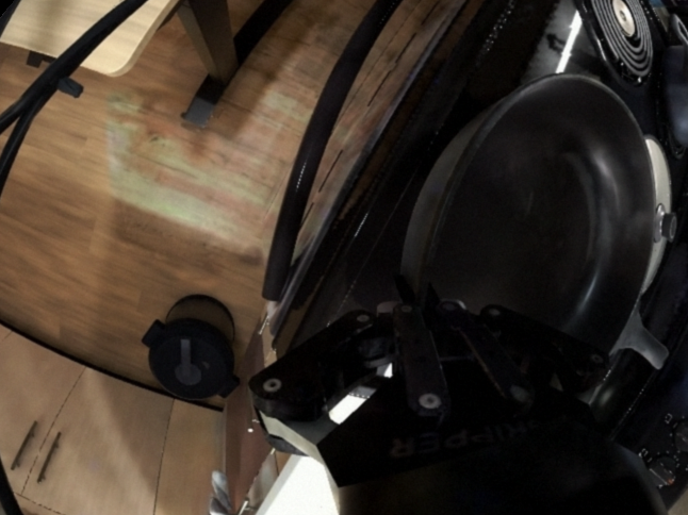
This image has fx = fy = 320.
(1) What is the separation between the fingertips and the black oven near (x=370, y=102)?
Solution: Roughly 23.8 cm
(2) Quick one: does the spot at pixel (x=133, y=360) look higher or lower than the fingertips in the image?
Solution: Lower
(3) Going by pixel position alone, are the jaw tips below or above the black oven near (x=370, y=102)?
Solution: Below
